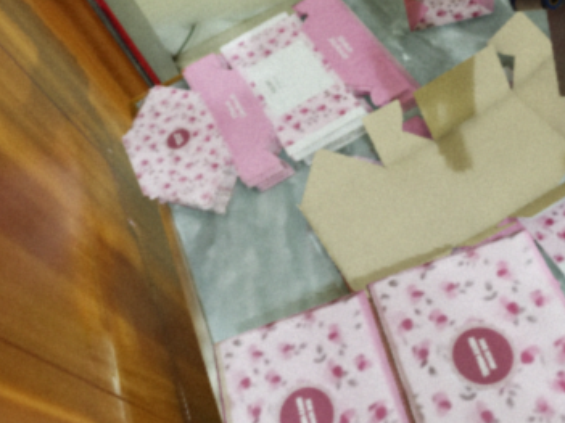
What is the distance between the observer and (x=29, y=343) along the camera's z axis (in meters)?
0.450

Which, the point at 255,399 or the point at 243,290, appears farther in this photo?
the point at 243,290

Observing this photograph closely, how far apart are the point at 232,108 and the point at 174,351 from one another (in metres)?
0.347

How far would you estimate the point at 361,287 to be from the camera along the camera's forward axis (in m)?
0.604

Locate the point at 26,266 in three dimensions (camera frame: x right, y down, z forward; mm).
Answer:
(-221, 47, 506)

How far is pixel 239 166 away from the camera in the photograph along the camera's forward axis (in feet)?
2.542

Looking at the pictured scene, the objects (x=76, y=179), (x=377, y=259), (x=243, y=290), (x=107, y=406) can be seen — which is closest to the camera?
(x=107, y=406)

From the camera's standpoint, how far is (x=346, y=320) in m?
0.393

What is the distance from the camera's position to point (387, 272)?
2.002 ft

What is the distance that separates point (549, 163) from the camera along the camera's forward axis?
25.30 inches

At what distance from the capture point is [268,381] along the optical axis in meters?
0.388

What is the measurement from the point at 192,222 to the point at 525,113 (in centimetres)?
43.6

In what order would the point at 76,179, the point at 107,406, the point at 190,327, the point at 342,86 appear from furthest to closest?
1. the point at 190,327
2. the point at 342,86
3. the point at 76,179
4. the point at 107,406

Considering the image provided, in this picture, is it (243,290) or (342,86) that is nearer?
(243,290)

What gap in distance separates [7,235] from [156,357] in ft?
0.827

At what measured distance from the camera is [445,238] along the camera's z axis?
2.053 ft

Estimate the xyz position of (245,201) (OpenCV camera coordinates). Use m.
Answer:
(-0.048, -0.012, 0.757)

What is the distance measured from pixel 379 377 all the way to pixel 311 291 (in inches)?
11.49

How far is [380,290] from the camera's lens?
0.396 metres

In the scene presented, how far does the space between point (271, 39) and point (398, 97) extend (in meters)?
0.245

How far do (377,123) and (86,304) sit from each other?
0.388 m

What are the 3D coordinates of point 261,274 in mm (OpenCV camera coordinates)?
(-25, 75, 690)

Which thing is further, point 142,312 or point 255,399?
point 142,312
